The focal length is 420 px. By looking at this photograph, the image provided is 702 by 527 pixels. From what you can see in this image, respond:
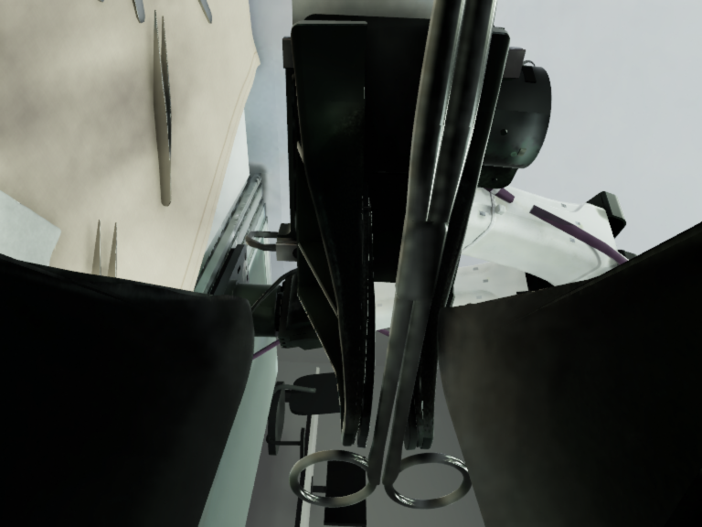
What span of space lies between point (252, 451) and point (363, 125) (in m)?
0.75

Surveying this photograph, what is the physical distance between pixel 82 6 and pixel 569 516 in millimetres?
293

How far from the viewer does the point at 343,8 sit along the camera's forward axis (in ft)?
0.47

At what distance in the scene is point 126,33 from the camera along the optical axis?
0.881ft

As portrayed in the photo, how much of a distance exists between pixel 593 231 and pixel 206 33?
39.9 centimetres

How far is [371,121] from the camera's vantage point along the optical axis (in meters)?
0.15

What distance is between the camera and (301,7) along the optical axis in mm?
142

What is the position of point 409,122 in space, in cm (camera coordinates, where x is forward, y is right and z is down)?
(14.7, 2.1, -4.9)

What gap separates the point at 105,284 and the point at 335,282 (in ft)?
0.28

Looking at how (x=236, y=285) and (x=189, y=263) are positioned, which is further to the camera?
(x=236, y=285)

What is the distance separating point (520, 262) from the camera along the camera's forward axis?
347 millimetres

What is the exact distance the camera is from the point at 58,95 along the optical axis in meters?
0.21

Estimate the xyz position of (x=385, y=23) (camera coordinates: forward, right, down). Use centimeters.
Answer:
(13.1, 1.1, -7.4)

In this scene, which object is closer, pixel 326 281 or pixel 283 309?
pixel 326 281

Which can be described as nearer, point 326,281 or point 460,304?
point 326,281

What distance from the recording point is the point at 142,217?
0.991 feet

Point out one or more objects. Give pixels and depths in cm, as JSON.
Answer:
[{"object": "long metal needle holder", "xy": [440, 162], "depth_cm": 7.4}, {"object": "silver tweezers", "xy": [161, 78], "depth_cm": 30.5}]

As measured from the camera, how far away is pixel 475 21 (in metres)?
0.06
